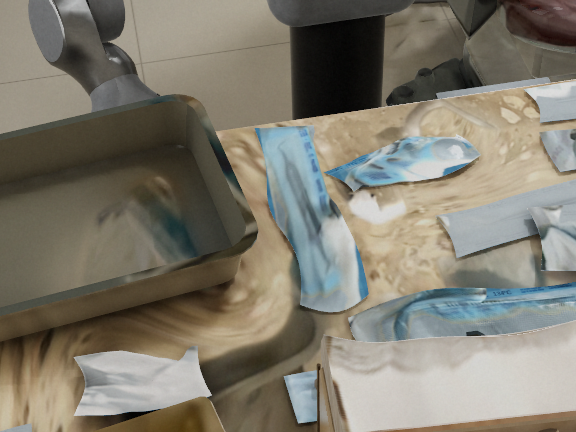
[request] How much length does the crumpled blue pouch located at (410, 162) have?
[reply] 145 mm
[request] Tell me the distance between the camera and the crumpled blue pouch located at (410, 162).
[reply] 1068 mm
